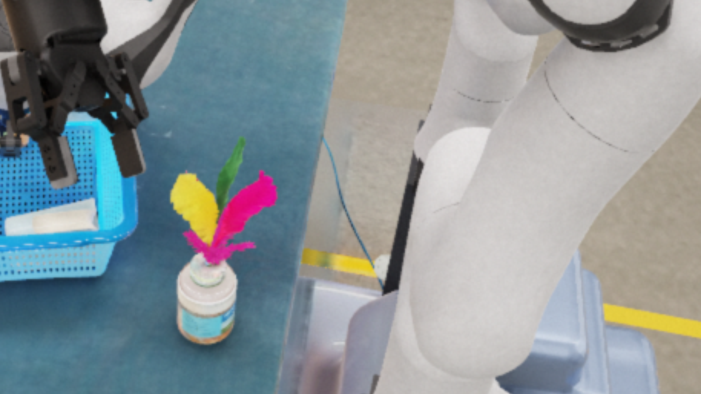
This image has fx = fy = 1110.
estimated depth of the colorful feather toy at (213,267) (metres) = 1.24
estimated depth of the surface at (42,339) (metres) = 1.27
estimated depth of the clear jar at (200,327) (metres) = 1.27
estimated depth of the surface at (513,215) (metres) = 0.87
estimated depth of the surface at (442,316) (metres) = 0.88
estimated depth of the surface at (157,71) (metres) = 1.19
